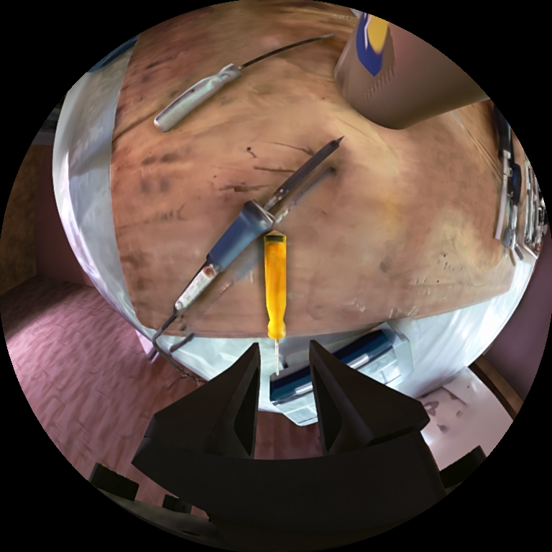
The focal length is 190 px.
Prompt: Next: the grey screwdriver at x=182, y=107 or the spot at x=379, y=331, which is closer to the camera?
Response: the grey screwdriver at x=182, y=107

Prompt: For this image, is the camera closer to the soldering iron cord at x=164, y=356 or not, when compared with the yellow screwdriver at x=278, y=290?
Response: no

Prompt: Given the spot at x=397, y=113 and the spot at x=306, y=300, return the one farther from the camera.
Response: the spot at x=306, y=300

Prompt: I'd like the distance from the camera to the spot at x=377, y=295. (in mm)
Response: 186 mm

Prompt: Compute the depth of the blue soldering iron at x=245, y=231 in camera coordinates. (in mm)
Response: 137 mm

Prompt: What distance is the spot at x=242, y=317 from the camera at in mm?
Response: 193 mm

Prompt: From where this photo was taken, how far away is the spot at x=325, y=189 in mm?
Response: 149 mm

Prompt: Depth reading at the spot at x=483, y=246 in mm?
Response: 163 mm

